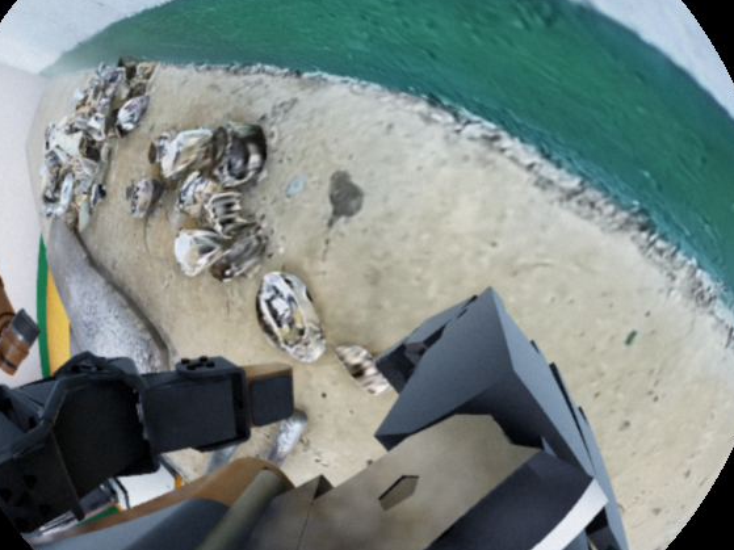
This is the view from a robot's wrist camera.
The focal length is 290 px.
Could you estimate how far the oyster shell seen at <234, 260> is from the camera?
Answer:
Looks like 213 mm.
Could you estimate how far the striped shell seen at <368, 370> is from the camera?
Answer:
Looks like 179 mm.
Could you estimate how far the spot at <185, 148> is from the camera?
Answer:
Looks like 211 mm.
Could you estimate how far the spot at <112, 314> is from the camera?
Answer:
Looks like 275 mm.
Could you estimate how far the spot at <218, 138> is from the camera?
Answer:
Looks like 198 mm.
